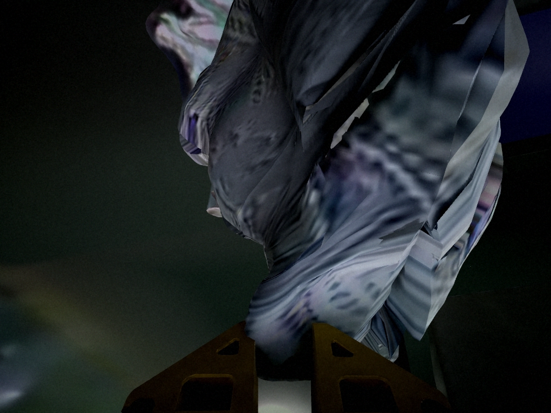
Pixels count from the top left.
Could you tell me how far apart the spot at (427, 279) and the spot at (155, 39) really are (metres)? Answer in JSON.
=> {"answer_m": 0.285}
How far into the scene is the spot at (155, 39), counting from the camera (metres)? Answer in JSON.
=> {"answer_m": 0.333}
the spot at (254, 227) vs the spot at (427, 279), which is further away
Answer in JSON.
=> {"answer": "spot at (254, 227)"}
